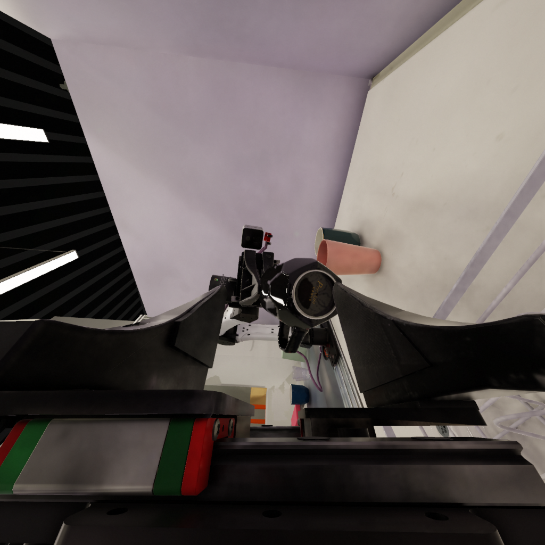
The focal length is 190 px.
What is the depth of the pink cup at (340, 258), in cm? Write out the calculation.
Physical size ~ 14.6 cm
Edge pixels: (317, 254), (379, 266)
Size in pixels = sqrt((379 - 317)**2 + (266 - 254)**2) = 63 px
Distance = focal length * physical size / size in pixels = 190 * 14.6 / 63 = 44.0 cm
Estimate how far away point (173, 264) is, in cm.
89.1
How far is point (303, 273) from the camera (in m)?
0.171
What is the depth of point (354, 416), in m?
0.065
